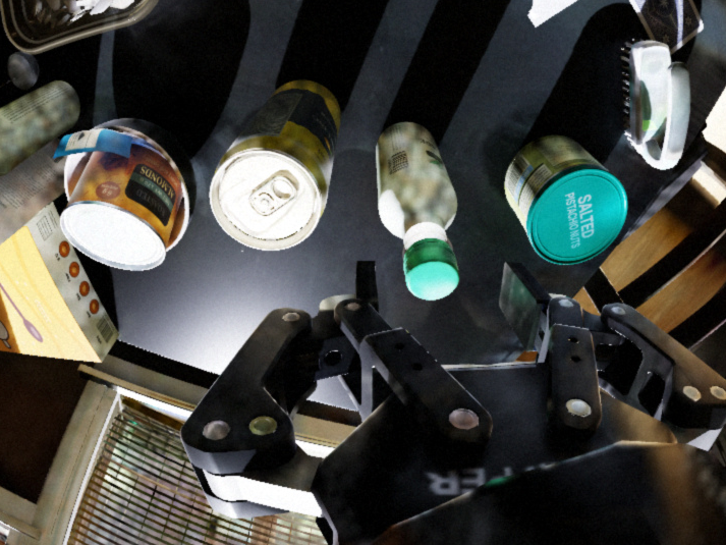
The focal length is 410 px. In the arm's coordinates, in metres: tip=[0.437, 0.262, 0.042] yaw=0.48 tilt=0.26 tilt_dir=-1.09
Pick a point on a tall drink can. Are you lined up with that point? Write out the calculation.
Tall drink can: pixel (271, 156)
Going straight down, the gripper lands at: (435, 264)
Error right in the picture: about -0.073 m
Error up in the picture: about 0.041 m
Picture right, in the arm's axes = (cos(yaw), sin(yaw)) = (cos(0.48), sin(0.48)) = (0.887, 0.462)
Picture up, in the arm's axes = (-sin(yaw), cos(yaw)) = (-0.462, 0.887)
Move = error right * picture right + error up * picture up = -0.073 * (0.887, 0.462) + 0.041 * (-0.462, 0.887) = (-0.084, 0.003) m
Goal = tip + move = (0.437, 0.262) + (-0.084, 0.003) = (0.353, 0.265) m
Distance to move = sqrt((-0.084)^2 + 0.003^2) = 0.084 m
Lined up (within 0.02 m)? 0.084 >= 0.02, so no
